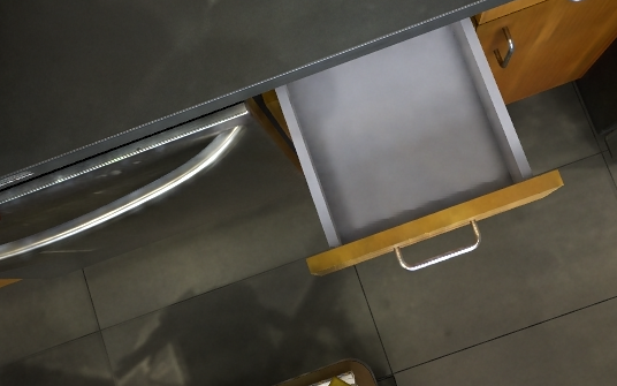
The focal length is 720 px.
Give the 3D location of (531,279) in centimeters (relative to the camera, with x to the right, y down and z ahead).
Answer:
(48.8, 18.9, 156.2)

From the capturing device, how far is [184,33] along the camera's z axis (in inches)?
32.20

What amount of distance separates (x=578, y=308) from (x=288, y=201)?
680mm

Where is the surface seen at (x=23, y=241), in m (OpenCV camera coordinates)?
(-0.352, 0.060, 0.895)

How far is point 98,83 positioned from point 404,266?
0.413m

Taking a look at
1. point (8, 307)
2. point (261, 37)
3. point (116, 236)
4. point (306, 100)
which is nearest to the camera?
point (261, 37)

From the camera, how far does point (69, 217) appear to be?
1049 mm

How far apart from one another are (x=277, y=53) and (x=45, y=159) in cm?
28.9

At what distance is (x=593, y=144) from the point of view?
158.4 centimetres

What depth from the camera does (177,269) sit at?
1659 millimetres

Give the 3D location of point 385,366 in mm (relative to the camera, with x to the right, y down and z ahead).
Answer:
(168, 382, 1575)

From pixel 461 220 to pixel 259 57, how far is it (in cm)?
28.9

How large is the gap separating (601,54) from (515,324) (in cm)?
59.2

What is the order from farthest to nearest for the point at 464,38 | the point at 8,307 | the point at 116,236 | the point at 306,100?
the point at 8,307 → the point at 116,236 → the point at 306,100 → the point at 464,38

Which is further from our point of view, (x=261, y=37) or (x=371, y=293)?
(x=371, y=293)

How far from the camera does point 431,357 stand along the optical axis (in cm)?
156.5

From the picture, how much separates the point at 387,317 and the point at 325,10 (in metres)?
0.934

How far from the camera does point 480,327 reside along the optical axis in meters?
1.561

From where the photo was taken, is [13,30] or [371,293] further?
[371,293]

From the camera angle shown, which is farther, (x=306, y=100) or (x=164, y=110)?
(x=306, y=100)

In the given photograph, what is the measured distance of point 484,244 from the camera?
1584mm

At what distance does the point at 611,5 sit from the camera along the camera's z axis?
1053mm

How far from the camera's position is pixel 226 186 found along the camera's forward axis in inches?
47.91
